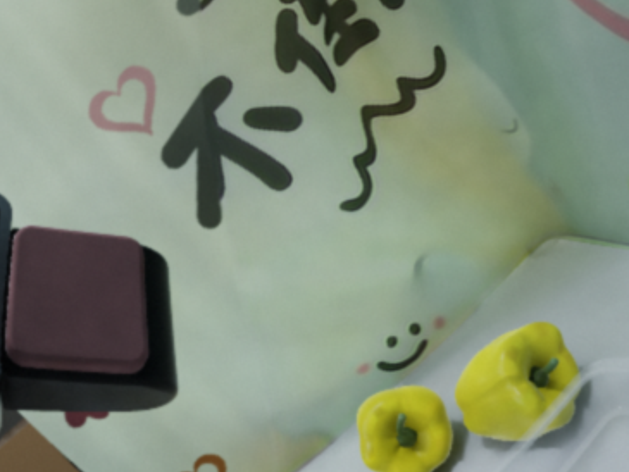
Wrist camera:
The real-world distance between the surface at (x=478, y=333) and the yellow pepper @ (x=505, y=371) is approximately 0.215 metres.
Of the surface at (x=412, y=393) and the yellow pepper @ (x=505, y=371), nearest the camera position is the yellow pepper @ (x=505, y=371).
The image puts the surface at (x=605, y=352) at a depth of 0.410 metres.
